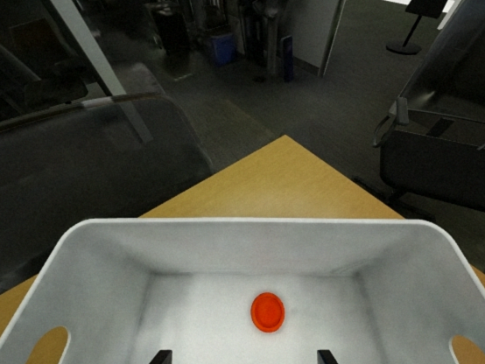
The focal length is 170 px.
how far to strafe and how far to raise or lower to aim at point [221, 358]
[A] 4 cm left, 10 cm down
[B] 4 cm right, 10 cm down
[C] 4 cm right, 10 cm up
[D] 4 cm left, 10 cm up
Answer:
A
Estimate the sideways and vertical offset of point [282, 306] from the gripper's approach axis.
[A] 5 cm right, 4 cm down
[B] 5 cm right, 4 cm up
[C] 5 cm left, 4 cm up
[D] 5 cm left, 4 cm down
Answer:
A
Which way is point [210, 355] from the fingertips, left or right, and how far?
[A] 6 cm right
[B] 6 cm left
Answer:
B
